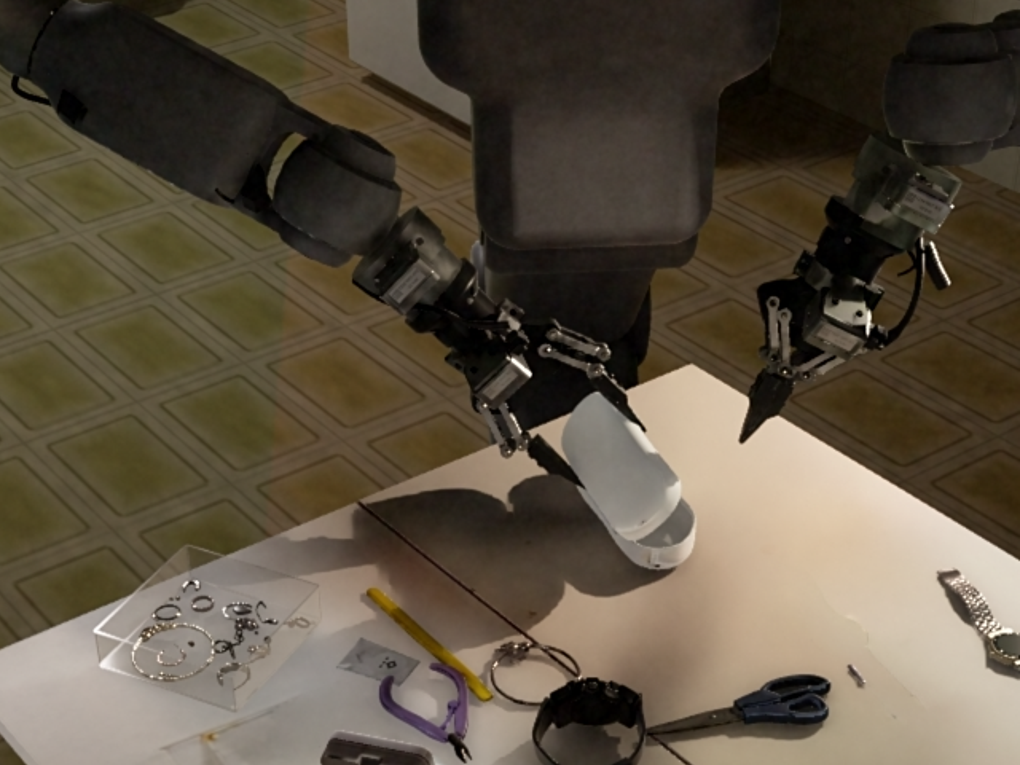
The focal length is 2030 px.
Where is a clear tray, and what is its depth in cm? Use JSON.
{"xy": [217, 568], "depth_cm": 156.3}
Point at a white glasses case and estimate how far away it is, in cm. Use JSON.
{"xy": [617, 474], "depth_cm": 157.7}
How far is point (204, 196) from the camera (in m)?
1.528
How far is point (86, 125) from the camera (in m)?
1.527
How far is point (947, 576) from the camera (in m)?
1.553
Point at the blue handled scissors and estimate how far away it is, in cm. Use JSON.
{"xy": [772, 708], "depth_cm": 142.4}
